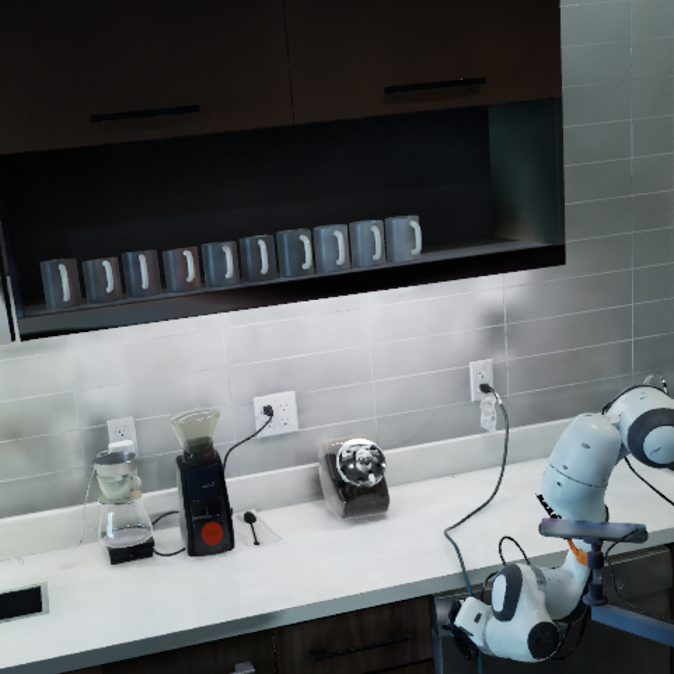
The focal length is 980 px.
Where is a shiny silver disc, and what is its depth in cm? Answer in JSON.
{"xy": [355, 470], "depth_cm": 248.8}
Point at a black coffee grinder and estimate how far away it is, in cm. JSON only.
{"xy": [206, 505], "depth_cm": 239.3}
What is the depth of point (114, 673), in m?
2.052
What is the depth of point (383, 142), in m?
2.535
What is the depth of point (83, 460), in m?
2.546
